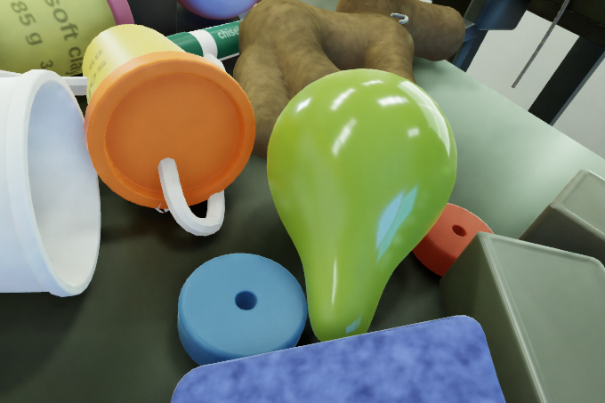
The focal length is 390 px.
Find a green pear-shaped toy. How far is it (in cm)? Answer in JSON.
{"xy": [342, 130], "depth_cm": 10.0}
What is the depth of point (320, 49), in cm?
19.3
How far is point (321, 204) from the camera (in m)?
0.103
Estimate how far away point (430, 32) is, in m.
0.282
